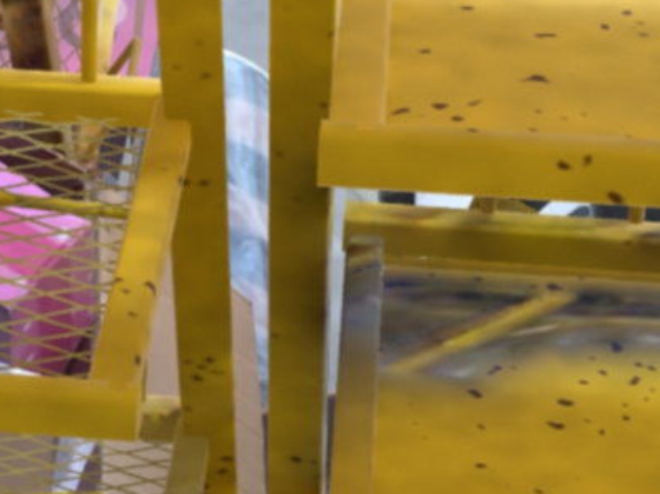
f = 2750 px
how much further back is the surface at [164, 299] compared to the surface at [425, 351]
Give it in meters. Round it. Just the number.
0.52
Is the surface at [462, 459] further away from the camera than the surface at [99, 50]?
no
Depth of the surface at [284, 428] from the viewer? Give it in meters. Round it. Just the number.
0.89
In three-dimensional space, how far apart are the surface at [525, 67] and the surface at [99, 50]? Give it in meters. Round it. Just the number.
0.85
